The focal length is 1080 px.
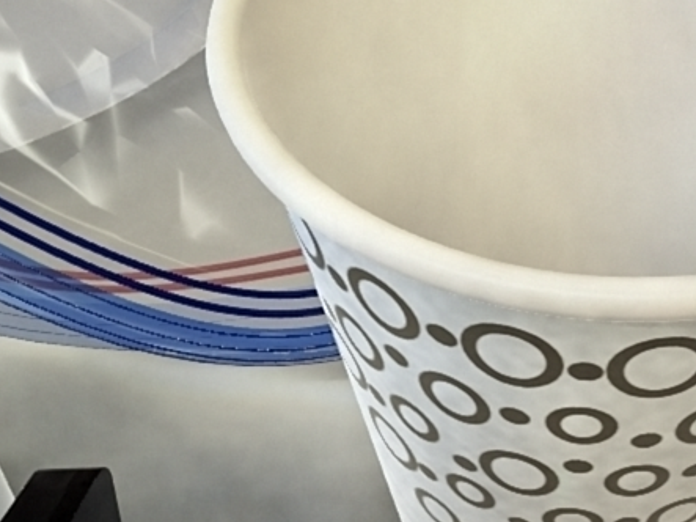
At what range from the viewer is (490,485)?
128 mm

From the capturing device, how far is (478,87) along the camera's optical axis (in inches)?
6.68

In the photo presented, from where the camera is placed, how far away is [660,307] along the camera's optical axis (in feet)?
0.29

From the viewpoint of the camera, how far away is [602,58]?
16.7 centimetres

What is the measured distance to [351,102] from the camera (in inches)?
6.09

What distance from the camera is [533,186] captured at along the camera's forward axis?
0.605 ft

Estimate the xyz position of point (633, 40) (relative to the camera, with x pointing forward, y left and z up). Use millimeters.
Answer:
(163, -44, 34)

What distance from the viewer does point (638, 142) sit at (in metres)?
0.17

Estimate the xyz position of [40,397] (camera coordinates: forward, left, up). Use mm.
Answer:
(236, 63, -28)

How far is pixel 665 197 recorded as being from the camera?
17.9 centimetres

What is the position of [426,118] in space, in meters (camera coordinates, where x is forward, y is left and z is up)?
(0.168, -0.013, 0.022)

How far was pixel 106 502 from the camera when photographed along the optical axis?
0.12 meters
